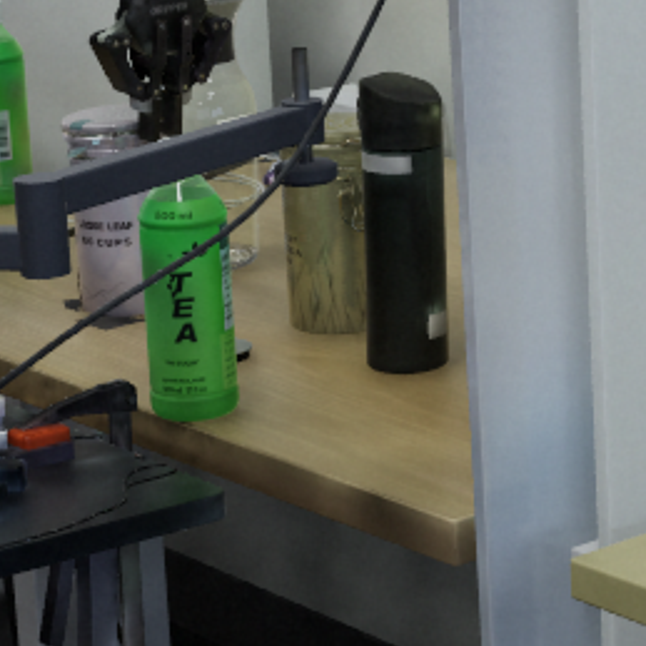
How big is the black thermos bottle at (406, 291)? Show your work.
True span ≈ 17.6 cm
Opposite edges: (402, 150), (409, 373)
Span in pixels = √((409 − 402)² + (373 − 150)²) = 223 px
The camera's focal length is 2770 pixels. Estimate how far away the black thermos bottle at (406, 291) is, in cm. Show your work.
Distance = focal length × true span / span in pixels = 2770 × 17.6 / 223 = 218.6 cm
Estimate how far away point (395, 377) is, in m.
2.140
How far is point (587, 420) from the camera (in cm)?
181.7
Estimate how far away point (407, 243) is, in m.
2.121
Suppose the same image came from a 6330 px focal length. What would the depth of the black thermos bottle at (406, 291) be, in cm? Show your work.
Distance = focal length × true span / span in pixels = 6330 × 17.6 / 223 = 499.6 cm
